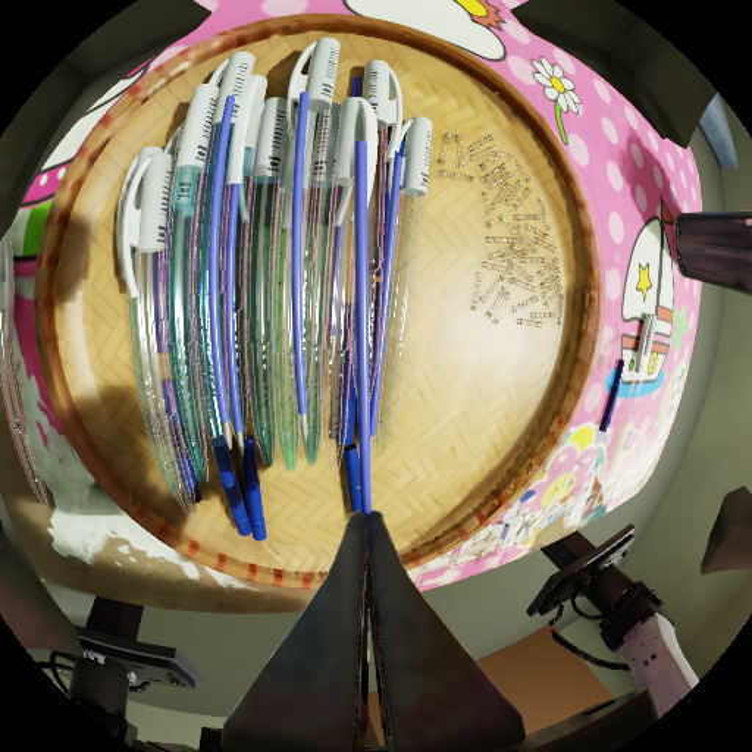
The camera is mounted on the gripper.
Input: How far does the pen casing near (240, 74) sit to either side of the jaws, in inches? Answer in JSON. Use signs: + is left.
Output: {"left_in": 1.6}
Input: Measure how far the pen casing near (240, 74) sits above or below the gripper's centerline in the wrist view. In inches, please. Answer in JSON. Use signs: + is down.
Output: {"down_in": -5.9}
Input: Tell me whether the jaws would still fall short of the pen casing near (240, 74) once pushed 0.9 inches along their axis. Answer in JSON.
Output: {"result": true}
